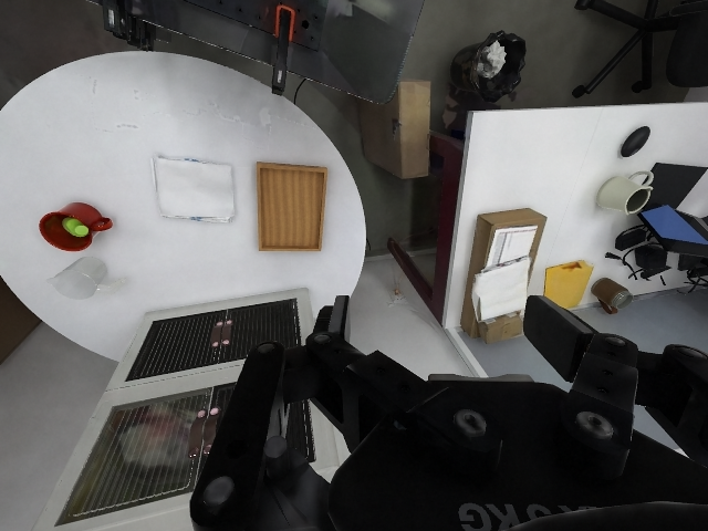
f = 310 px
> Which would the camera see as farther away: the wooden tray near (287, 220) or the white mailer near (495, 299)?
the white mailer
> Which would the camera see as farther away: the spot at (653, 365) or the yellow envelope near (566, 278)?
the yellow envelope near (566, 278)
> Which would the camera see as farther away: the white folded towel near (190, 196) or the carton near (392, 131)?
the carton
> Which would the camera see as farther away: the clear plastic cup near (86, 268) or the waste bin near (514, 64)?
the waste bin
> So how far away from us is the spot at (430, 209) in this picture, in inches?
about 70.3 in
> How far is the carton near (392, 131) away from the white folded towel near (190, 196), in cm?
about 72.1 cm
